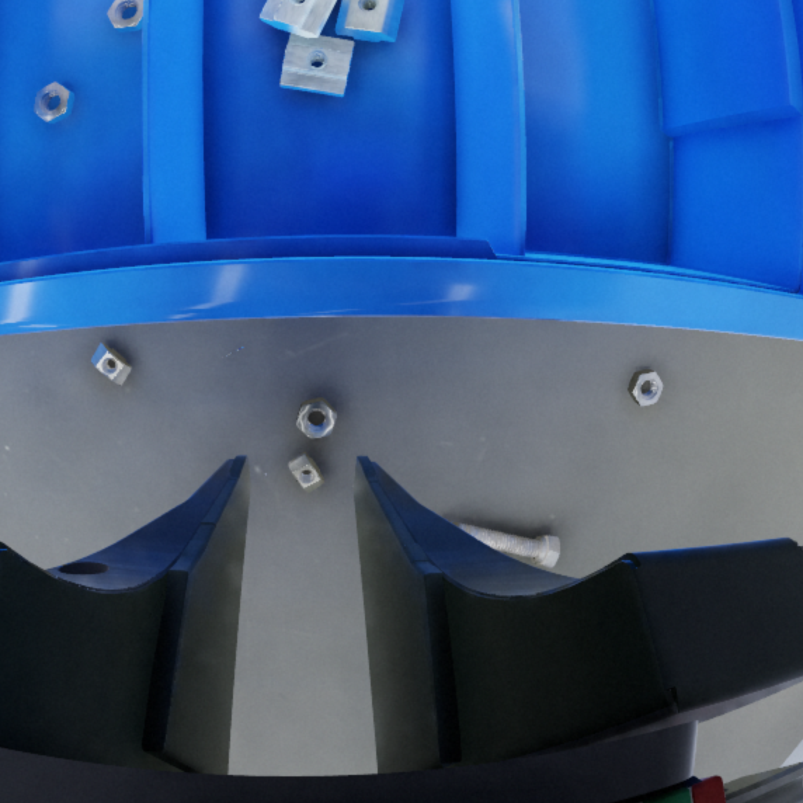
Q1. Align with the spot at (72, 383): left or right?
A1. left

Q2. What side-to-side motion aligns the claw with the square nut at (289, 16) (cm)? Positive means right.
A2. -0.3

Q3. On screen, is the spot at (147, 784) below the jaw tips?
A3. yes

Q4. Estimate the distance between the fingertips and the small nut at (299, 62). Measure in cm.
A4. 11.5

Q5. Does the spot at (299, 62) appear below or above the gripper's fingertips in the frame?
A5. above

